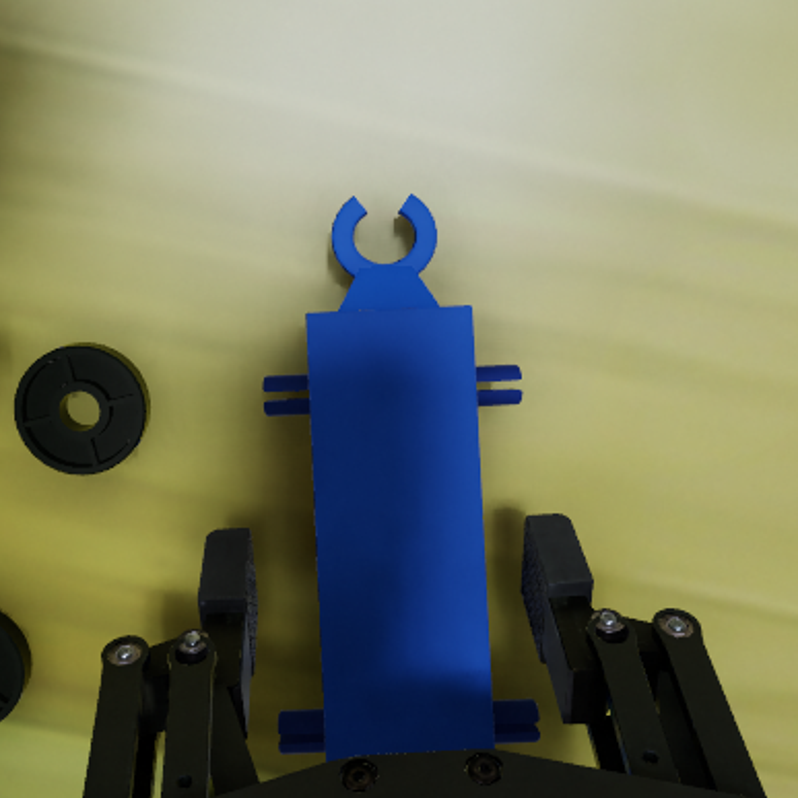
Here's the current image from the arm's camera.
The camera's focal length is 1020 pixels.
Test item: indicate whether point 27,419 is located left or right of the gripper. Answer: Left
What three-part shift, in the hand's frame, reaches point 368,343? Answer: Left 0 cm, up 3 cm, forward 2 cm
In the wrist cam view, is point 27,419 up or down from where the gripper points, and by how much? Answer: Up 1 cm
